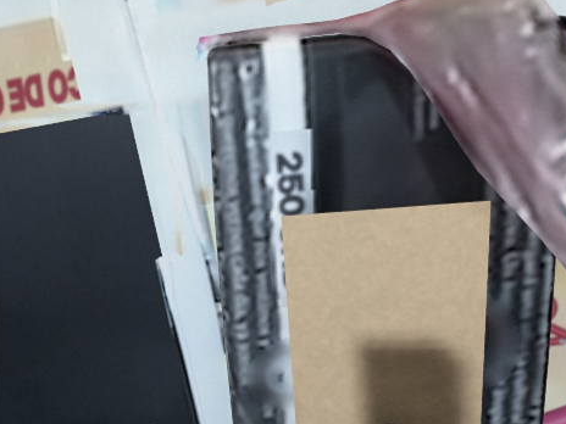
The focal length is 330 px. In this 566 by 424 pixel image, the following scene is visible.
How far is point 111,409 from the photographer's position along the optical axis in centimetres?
17.8

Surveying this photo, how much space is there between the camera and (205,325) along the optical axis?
174 mm

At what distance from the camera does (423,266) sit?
109mm

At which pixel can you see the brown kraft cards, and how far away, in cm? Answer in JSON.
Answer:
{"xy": [409, 303], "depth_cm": 11.1}

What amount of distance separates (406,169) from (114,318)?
16.2 centimetres

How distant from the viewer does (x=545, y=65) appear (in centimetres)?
9.0

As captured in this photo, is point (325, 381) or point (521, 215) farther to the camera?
point (325, 381)

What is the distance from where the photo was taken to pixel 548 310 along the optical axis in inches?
4.61

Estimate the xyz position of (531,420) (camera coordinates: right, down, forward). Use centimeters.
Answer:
(8.5, 7.3, 12.4)

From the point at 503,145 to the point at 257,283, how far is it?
0.079 metres

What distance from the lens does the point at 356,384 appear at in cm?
11.6

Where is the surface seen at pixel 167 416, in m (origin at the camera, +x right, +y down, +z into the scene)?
(-0.067, 0.118, 0.181)

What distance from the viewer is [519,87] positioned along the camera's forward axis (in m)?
0.091

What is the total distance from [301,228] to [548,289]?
0.082 m

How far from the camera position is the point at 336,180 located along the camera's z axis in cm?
10.6

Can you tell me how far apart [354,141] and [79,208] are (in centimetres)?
13.9

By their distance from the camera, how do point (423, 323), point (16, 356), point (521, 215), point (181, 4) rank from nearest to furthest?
point (521, 215), point (423, 323), point (181, 4), point (16, 356)

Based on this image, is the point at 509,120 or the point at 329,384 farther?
the point at 329,384
